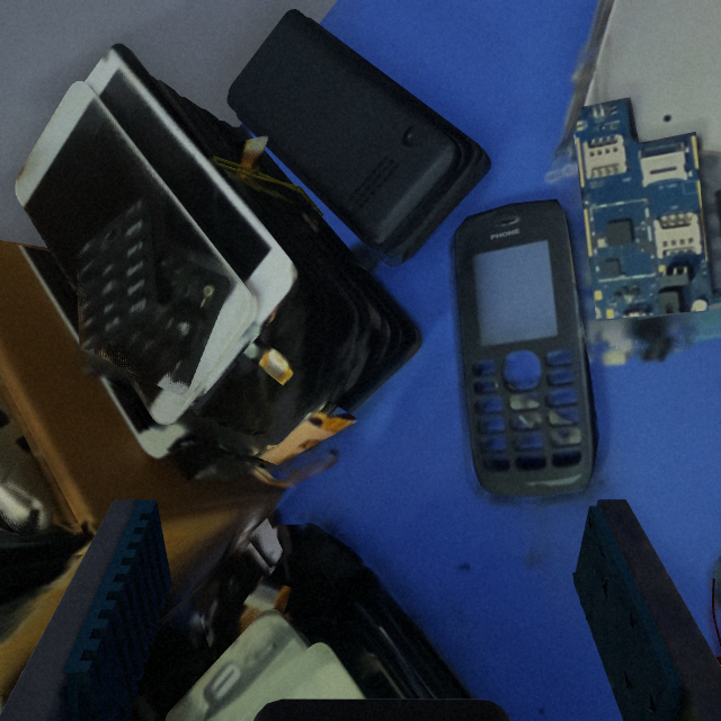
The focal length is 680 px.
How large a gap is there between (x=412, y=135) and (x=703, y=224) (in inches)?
4.04

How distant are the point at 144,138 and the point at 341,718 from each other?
223mm

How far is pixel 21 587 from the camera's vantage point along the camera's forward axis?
0.19 m

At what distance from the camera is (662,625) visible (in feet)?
0.37

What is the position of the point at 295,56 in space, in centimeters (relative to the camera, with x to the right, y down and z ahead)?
(-2.6, -12.3, 27.4)

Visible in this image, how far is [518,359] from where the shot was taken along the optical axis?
0.24 metres

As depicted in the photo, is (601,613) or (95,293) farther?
(95,293)

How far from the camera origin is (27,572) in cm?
18.5

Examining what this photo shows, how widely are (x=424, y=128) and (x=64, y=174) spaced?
0.435 ft

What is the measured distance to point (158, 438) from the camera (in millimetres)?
244

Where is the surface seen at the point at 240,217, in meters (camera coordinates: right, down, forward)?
(-0.038, -0.045, 0.216)

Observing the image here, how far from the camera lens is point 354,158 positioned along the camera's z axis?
25.6 centimetres

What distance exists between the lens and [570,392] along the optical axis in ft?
0.76

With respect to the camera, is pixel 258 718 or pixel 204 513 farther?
pixel 204 513

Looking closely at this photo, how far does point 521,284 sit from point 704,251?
6.1 centimetres

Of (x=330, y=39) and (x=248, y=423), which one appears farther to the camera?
(x=330, y=39)

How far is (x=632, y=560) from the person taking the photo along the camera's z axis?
0.12m
